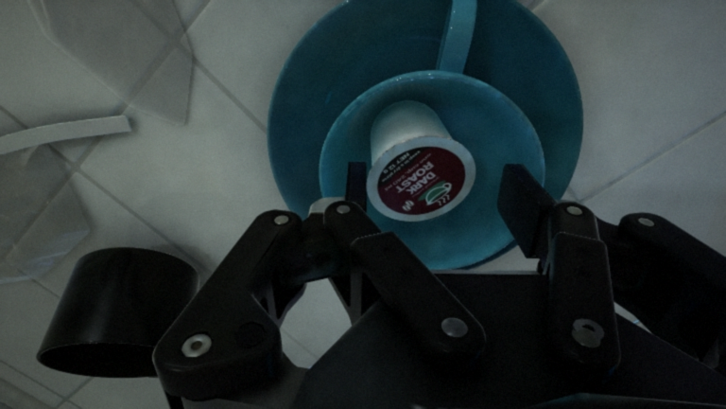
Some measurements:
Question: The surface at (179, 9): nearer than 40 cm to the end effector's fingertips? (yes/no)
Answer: Yes.

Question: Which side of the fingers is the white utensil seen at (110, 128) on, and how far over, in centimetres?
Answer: Left by 17.5 cm.

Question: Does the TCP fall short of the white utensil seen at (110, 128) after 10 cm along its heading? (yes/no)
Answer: No.

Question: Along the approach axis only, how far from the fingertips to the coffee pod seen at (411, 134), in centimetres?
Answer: 1.2 cm.

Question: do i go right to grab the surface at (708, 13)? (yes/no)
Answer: Yes.

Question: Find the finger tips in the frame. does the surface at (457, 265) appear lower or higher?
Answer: Lower.

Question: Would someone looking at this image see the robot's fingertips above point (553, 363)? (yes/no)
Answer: Yes.

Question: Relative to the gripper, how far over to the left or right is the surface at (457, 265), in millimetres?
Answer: Right by 19 mm.

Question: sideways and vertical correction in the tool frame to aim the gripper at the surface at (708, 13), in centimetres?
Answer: Right by 13.8 cm, up by 6.0 cm.

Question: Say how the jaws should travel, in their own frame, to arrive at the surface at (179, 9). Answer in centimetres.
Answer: Left by 12.4 cm, up by 6.1 cm, forward by 7.7 cm.

